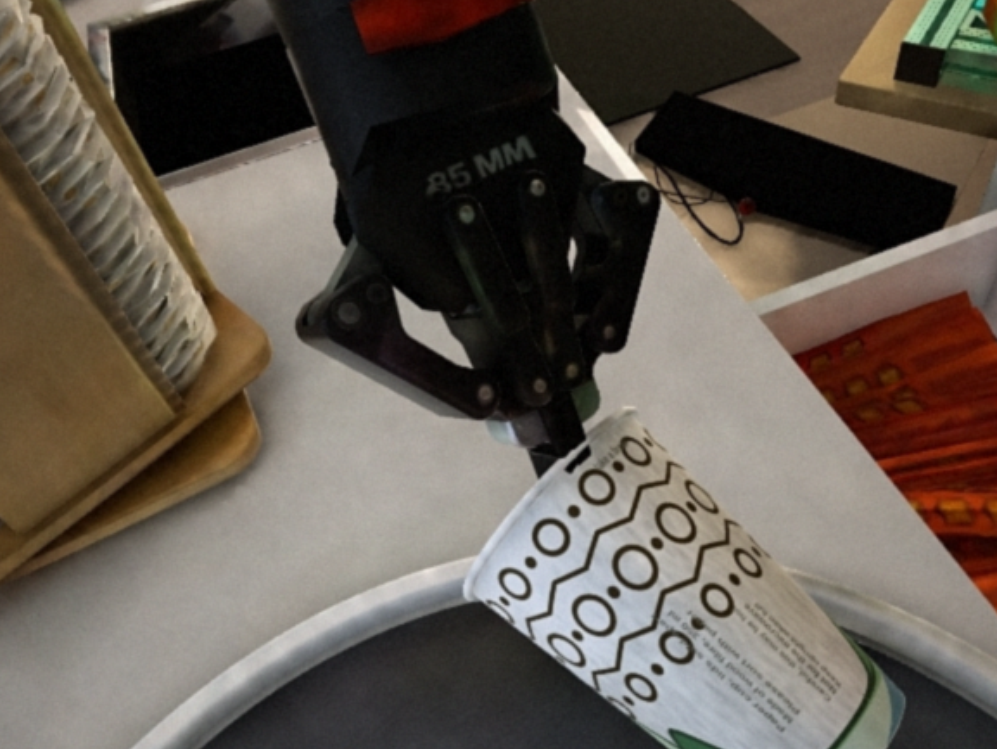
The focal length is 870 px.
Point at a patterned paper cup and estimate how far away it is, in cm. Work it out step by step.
Location: (628, 625)
Opposite edges: (615, 706), (773, 558)
Apparent size = √((773 - 615)² + (706 - 558)²) = 216 px
Real size ≈ 6.9 cm
Depth = focal length · real size / apparent size = 870 · 6.9 / 216 = 27.8 cm
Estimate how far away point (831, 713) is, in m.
0.250
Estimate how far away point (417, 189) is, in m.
0.246
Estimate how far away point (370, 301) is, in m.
0.236
